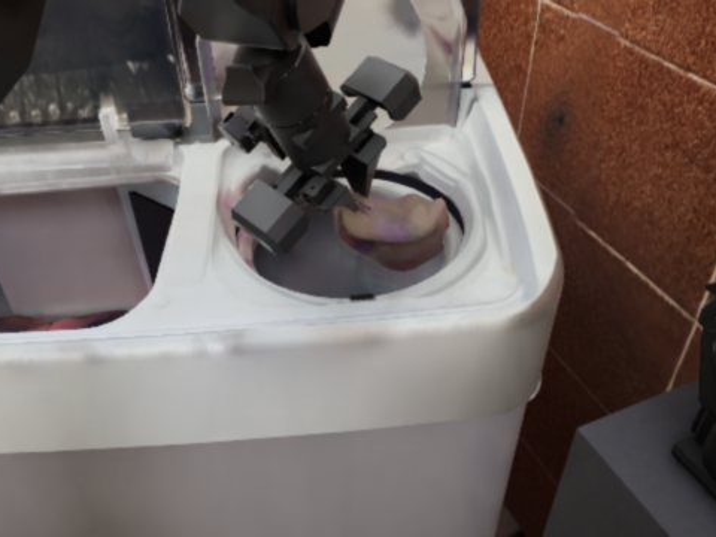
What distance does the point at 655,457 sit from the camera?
43.4 cm

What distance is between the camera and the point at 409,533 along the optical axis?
0.727m

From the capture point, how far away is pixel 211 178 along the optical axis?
2.132 ft

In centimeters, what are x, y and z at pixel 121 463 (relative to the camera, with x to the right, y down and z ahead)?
(-21.2, 17.5, 61.2)

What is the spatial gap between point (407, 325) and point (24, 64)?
344 mm

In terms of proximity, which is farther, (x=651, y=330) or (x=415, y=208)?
(x=651, y=330)

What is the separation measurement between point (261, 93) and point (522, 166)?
0.261 metres

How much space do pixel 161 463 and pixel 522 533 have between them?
2.652 feet

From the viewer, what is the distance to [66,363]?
49.3cm

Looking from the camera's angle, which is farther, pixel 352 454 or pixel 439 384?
pixel 352 454

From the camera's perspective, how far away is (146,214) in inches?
32.80

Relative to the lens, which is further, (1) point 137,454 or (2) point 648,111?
(2) point 648,111

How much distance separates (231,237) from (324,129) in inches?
6.29

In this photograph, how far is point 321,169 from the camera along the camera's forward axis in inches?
21.47

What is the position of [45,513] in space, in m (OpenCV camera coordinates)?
(-0.302, 0.237, 0.656)

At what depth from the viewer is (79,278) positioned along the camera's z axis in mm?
935

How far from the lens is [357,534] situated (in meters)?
0.722
